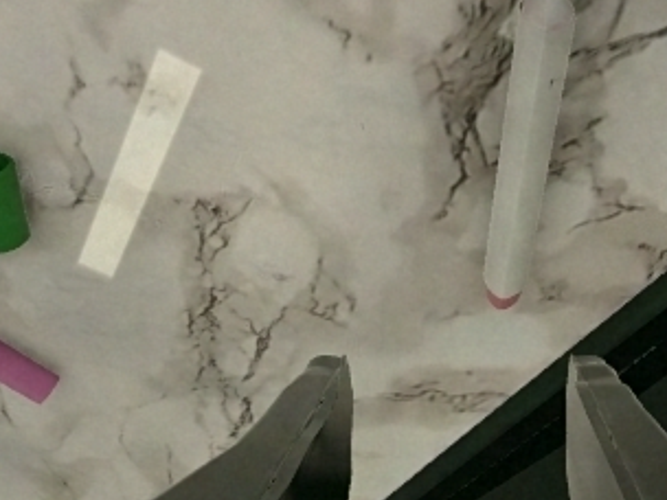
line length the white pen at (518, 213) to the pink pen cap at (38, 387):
7.9 inches.
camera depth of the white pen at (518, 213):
8.7 inches.
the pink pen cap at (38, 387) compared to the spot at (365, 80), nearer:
The spot at (365, 80).
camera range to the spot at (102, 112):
9.8 inches.
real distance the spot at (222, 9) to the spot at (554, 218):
3.8 inches.
